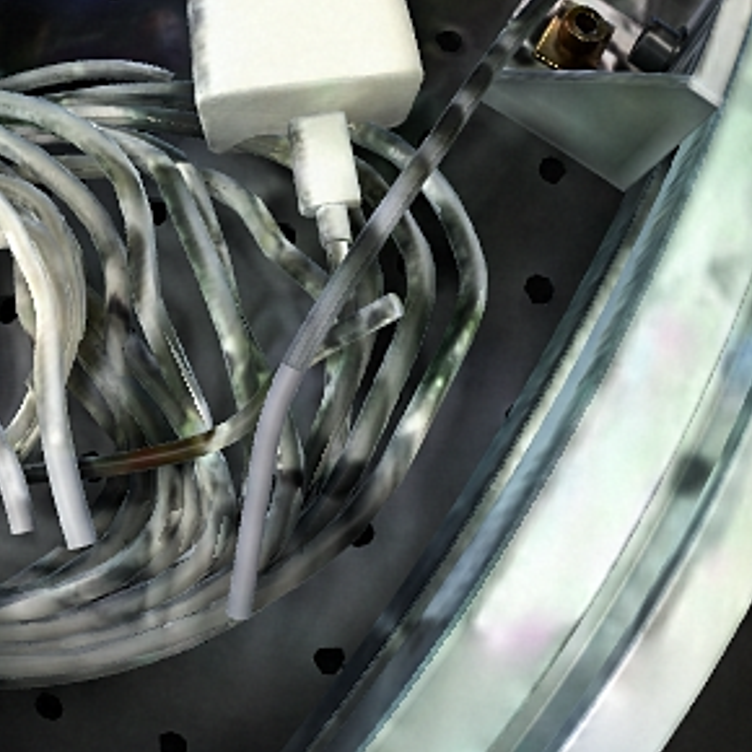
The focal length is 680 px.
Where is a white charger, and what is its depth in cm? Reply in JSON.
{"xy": [270, 16], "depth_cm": 11.3}
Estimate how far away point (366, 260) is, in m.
0.099
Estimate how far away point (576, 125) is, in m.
0.121
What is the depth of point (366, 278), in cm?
11.7
